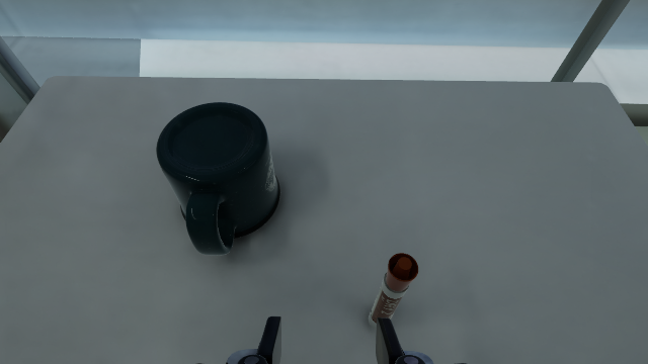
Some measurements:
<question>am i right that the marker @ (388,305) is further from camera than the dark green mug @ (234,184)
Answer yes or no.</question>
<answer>No.</answer>
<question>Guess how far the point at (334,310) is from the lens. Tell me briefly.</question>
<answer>That's 32.9 centimeters.</answer>
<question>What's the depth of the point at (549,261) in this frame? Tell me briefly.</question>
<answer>Around 35.9 centimeters.</answer>
